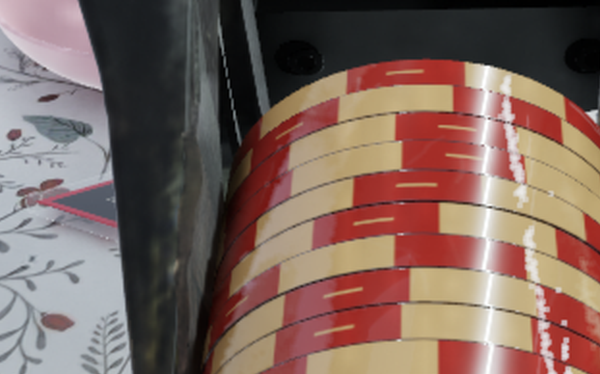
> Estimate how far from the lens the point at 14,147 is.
19.9 inches.
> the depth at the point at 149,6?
4.9 inches.
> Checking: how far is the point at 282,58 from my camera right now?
7.2 inches.
